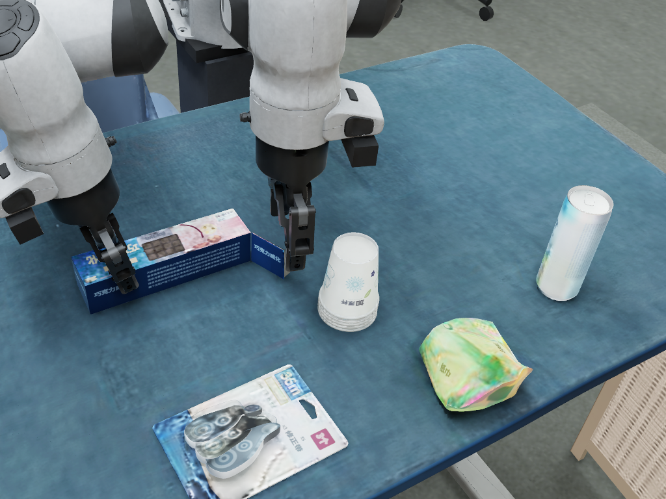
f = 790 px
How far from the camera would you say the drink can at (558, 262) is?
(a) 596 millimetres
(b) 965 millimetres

(b) 965 millimetres

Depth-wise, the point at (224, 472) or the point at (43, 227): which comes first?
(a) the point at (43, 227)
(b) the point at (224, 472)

(b) the point at (224, 472)

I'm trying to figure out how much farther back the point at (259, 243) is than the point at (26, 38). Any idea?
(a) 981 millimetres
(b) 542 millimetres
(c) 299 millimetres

(c) 299 millimetres

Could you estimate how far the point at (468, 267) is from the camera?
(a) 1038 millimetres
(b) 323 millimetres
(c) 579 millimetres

(a) 1038 millimetres

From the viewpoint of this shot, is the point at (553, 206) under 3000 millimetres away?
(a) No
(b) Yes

(b) Yes

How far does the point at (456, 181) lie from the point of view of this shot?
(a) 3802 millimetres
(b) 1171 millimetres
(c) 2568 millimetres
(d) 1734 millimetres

(b) 1171 millimetres

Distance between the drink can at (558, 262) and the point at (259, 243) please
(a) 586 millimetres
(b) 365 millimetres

(b) 365 millimetres

